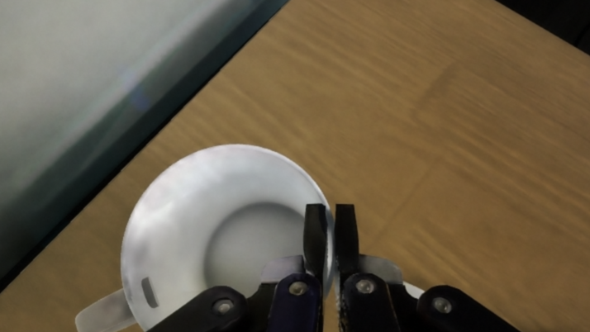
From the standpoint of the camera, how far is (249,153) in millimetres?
156

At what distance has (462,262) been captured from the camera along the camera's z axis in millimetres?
230

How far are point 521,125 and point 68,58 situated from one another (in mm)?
291

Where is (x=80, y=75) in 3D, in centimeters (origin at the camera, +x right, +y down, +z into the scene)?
(-14.4, -6.1, 29.6)

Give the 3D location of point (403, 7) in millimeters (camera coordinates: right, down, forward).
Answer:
(76, -110, 287)

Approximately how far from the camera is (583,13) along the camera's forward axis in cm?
111.4

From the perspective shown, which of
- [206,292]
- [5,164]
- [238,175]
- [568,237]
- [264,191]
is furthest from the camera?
[5,164]

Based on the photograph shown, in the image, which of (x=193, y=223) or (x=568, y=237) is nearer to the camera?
(x=193, y=223)

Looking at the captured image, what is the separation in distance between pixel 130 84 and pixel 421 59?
222 mm

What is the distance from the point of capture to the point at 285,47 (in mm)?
285

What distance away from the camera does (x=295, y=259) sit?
0.408 feet

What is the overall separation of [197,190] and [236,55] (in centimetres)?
13.7

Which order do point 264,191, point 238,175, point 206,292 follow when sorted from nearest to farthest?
point 206,292
point 238,175
point 264,191

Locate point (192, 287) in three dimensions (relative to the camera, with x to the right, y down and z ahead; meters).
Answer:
(-0.046, 0.056, 0.194)

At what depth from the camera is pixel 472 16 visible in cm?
27.9

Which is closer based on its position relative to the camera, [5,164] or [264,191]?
[264,191]

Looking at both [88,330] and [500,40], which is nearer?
[88,330]

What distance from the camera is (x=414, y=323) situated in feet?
0.331

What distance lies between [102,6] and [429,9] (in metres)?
0.214

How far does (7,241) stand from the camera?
347mm

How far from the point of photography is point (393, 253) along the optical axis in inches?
9.27

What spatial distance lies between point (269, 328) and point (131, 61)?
0.922 ft

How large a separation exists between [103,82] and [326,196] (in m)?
0.188
